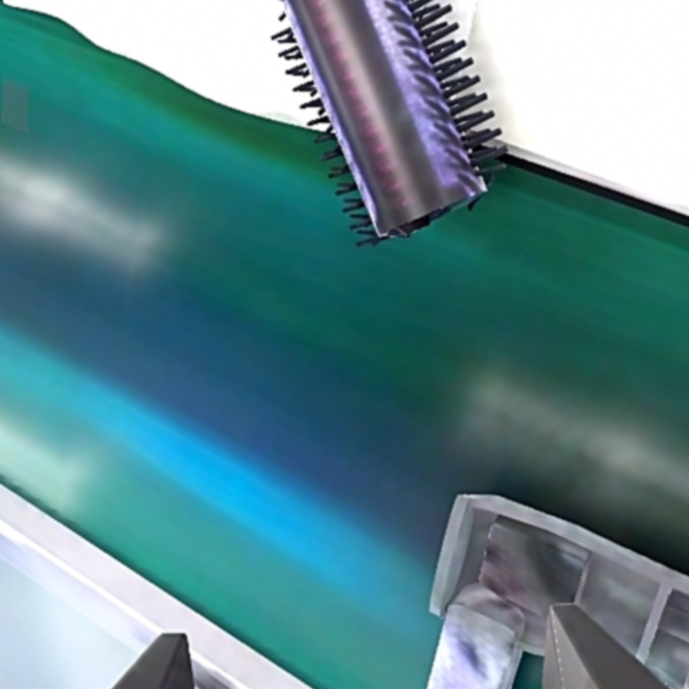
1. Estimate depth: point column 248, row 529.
Around 73.9 cm.
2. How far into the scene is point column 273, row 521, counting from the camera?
Around 72.1 cm.
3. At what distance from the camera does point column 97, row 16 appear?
Around 61.0 cm.
